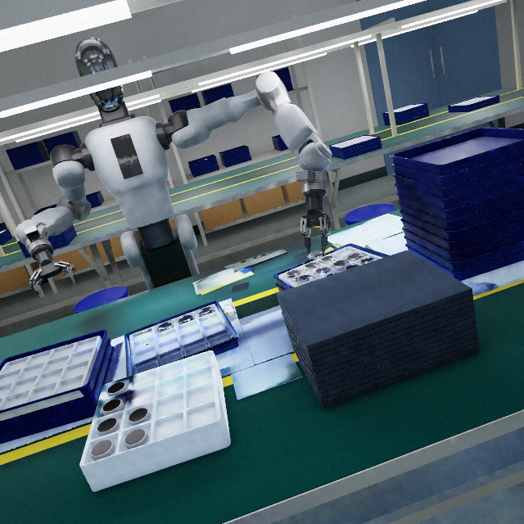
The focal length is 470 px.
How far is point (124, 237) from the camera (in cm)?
176.6
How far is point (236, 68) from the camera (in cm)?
295.1
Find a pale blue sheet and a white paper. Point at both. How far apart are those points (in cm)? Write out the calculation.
Pale blue sheet: at (244, 380), depth ≈ 105.1 cm
White paper: at (221, 278), depth ≈ 169.1 cm
Gap across the image ≈ 23.1 cm
Depth gap = 169.1 - 105.1 = 64.0 cm
Total distance = sqrt(gap across the image^2 + depth gap^2) = sqrt(23.1^2 + 64.0^2) = 68.0 cm
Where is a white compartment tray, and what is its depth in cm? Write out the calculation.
Location: (144, 417)
Edge pixels: (86, 442), (224, 396)
Size in the image = sqrt((224 - 86)^2 + (442 - 396)^2) = 145 px
Physical size ≈ 27.4 cm
Depth = focal length * physical size / size in the image = 470 * 27.4 / 145 = 88.8 cm
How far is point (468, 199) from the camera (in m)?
1.127
